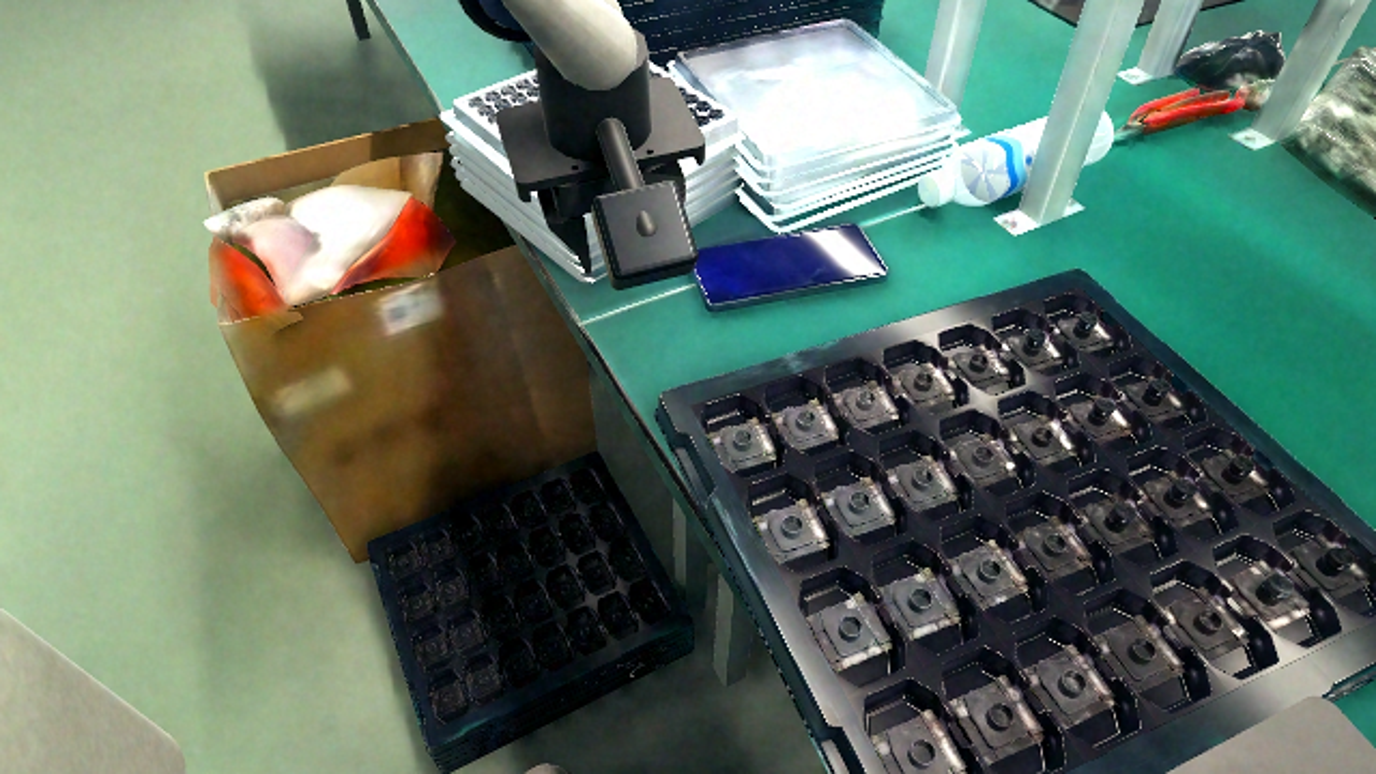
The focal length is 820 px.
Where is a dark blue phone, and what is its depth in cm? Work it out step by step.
Position in the image: (798, 252)
Opposite edges: (694, 282), (877, 252)
Span in the image = √((877 − 694)² + (282 − 252)²) = 185 px
True span ≈ 17.4 cm
Distance from the camera = focal length × true span ÷ span in the image = 820 × 17.4 ÷ 185 = 77.1 cm
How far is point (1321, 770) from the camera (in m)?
0.235
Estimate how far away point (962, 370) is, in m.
0.658
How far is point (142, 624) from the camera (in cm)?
132.1
